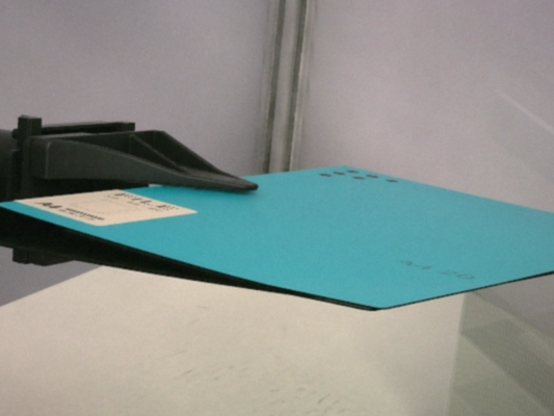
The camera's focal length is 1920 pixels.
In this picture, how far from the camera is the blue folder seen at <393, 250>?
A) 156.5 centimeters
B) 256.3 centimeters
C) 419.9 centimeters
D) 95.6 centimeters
D
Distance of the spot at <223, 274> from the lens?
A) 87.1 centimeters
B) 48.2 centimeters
A
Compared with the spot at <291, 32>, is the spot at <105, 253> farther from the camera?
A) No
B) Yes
A
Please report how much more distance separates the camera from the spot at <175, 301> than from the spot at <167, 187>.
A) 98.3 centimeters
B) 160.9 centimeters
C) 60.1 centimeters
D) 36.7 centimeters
C
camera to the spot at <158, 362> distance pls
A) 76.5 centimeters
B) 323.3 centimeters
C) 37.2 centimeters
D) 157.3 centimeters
D
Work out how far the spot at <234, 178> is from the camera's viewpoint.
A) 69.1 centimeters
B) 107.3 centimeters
B
